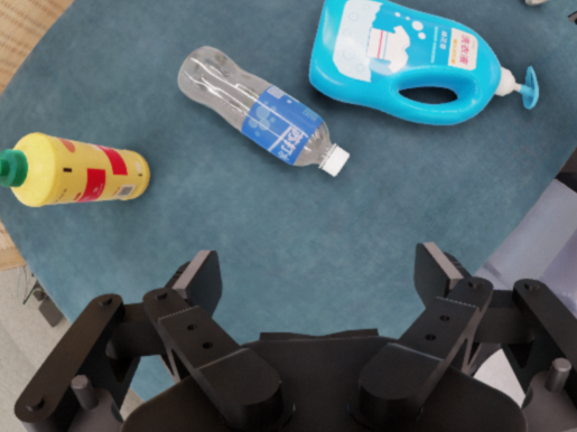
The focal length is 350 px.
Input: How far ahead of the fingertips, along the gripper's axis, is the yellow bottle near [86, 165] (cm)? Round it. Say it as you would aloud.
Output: thirteen centimetres
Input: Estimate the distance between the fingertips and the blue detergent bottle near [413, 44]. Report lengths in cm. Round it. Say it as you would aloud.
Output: twenty-nine centimetres
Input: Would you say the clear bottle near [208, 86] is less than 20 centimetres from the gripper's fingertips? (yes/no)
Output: no
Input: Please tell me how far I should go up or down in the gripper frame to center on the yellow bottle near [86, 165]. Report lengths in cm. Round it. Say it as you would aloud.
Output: three centimetres up
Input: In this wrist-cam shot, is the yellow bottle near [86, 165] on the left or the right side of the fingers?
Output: left
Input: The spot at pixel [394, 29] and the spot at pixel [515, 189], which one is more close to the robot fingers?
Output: the spot at pixel [394, 29]
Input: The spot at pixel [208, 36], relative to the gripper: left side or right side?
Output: left
